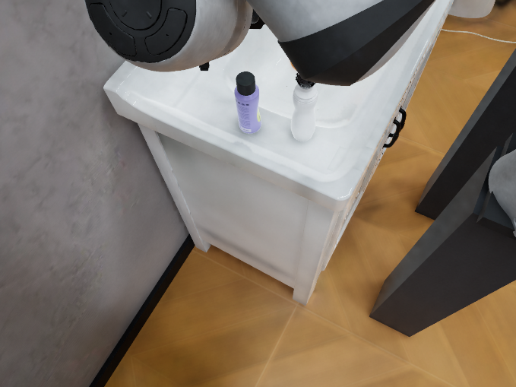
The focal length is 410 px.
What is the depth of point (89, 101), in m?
0.739
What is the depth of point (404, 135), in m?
1.665
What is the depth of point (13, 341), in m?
0.838
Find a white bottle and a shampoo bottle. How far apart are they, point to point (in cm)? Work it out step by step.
White bottle: pixel (301, 127), depth ≈ 71.7 cm
Shampoo bottle: pixel (251, 115), depth ≈ 72.1 cm
Difference in the image plane ≈ 9.0 cm
Depth difference = 72.1 - 71.7 = 0.4 cm
Distance = √(difference in the image plane² + depth difference²) = √(9.0² + 0.4²) = 9.0 cm
